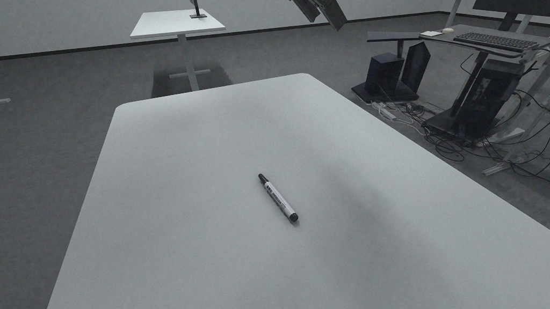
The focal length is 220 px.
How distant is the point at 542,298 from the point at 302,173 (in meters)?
0.39

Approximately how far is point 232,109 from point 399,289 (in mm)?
635

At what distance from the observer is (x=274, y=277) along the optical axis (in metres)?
0.33

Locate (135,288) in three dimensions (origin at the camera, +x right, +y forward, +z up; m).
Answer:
(-0.201, 0.321, -0.194)

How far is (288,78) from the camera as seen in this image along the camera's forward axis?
3.112 ft

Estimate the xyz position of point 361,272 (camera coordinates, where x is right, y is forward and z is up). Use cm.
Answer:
(12.8, 33.0, -17.5)

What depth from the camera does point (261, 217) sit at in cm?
40.9

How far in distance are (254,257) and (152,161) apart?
1.172 ft

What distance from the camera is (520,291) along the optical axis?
306mm

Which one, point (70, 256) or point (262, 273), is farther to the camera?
point (70, 256)

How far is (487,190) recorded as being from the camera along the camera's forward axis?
0.45 metres

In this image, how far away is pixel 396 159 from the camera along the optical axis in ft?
1.72

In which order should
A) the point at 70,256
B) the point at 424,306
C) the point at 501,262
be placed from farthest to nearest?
the point at 70,256 → the point at 501,262 → the point at 424,306

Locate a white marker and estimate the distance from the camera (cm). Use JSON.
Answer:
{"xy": [294, 216], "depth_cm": 39.1}

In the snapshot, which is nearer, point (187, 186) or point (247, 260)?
point (247, 260)

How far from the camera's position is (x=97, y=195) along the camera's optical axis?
463 millimetres

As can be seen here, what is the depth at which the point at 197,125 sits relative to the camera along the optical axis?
0.67 m

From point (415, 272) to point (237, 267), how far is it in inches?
10.43
